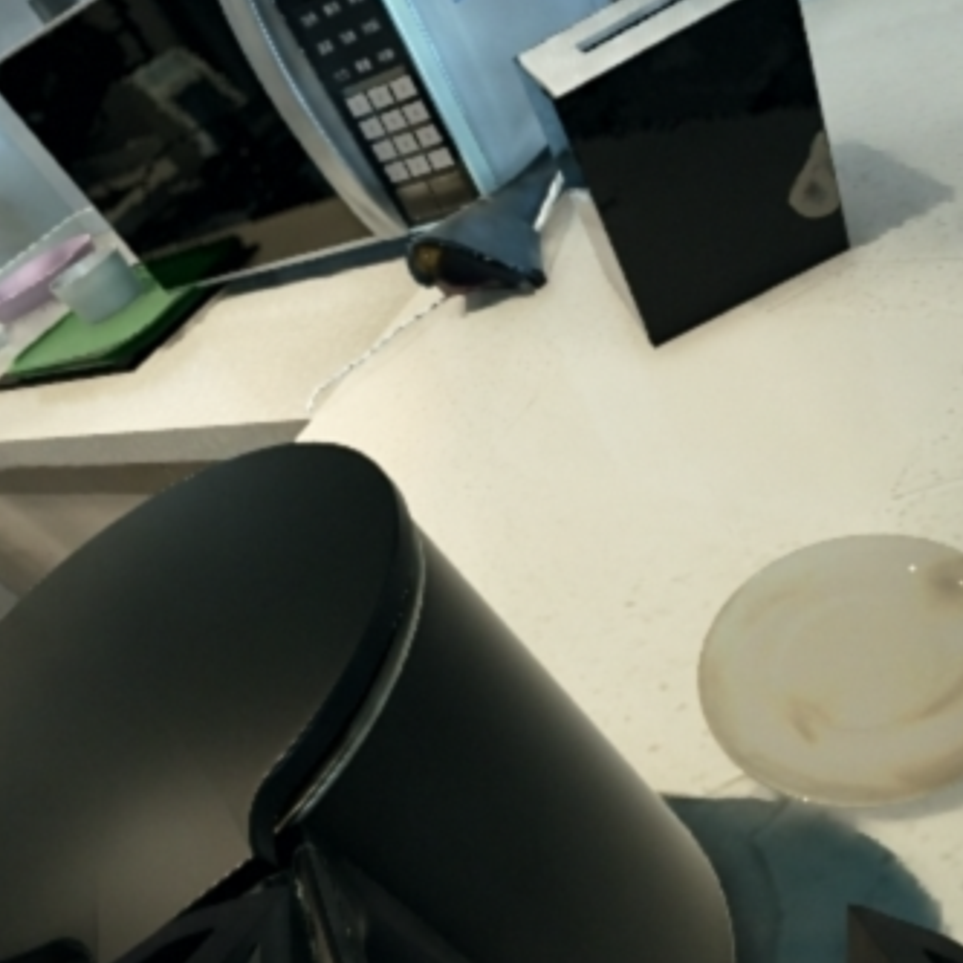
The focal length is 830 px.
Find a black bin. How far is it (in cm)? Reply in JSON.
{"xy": [695, 160], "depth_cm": 44.3}
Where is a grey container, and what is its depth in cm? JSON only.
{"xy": [99, 296], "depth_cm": 100.2}
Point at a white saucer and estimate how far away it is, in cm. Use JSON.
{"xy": [819, 655], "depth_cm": 30.8}
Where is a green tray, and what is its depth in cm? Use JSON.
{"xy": [59, 351], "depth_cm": 101.2}
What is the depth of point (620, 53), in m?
0.418
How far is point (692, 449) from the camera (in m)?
0.428
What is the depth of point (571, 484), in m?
0.450
